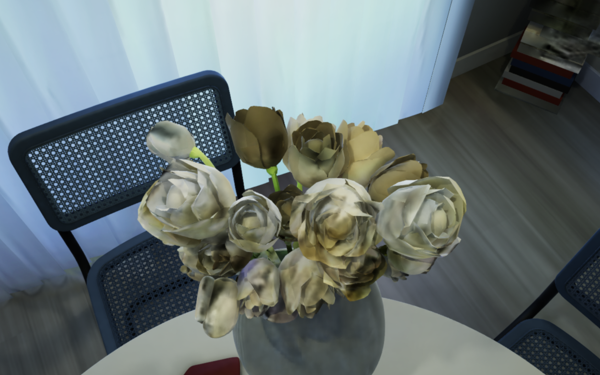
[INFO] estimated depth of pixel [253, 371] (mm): 726
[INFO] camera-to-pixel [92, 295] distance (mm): 1331
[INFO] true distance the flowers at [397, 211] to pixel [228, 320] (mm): 157
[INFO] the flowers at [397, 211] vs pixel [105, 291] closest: flowers at [397, 211]
